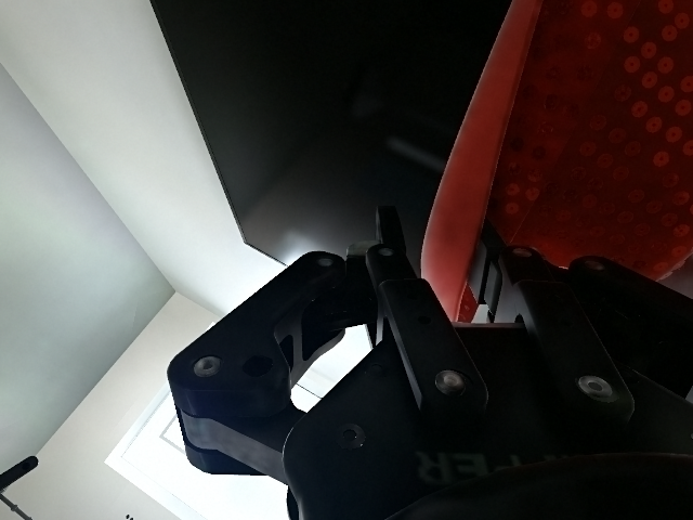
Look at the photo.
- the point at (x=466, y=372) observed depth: 0.076 metres.
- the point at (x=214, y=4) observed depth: 0.530 metres.
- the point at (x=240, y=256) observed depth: 1.924 metres.
